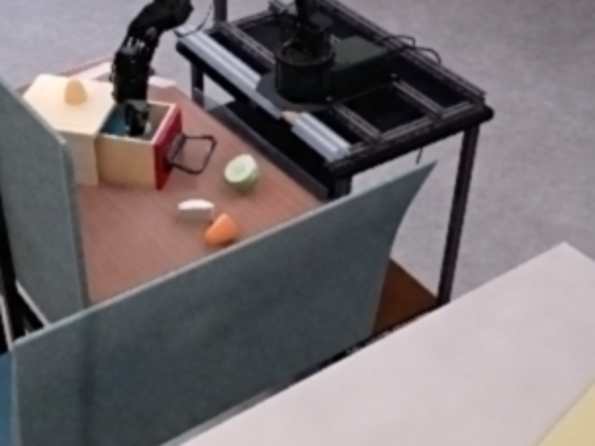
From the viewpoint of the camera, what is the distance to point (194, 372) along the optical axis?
1404 millimetres

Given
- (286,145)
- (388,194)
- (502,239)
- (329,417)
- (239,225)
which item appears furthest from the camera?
(502,239)

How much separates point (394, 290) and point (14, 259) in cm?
88.5

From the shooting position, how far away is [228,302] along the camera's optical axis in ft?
4.345

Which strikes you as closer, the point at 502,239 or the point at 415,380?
the point at 415,380

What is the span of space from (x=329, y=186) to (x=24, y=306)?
747 mm

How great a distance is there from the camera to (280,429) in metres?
1.124

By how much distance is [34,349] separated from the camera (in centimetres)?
110.3

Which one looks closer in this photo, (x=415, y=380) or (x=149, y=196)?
(x=415, y=380)

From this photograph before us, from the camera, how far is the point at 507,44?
3.277 meters

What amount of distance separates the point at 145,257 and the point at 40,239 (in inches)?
6.08

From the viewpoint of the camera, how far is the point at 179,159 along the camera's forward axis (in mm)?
1609

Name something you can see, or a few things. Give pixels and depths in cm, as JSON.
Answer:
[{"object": "drawer", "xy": [134, 155], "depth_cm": 151.2}]

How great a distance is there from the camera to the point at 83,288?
4.181 ft

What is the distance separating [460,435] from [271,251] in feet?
1.054

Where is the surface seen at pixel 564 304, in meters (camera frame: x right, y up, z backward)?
(0.324, -0.099, -1.300)

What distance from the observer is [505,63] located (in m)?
3.182

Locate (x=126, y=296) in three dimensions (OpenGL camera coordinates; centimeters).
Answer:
(-19.4, -8.4, -114.3)
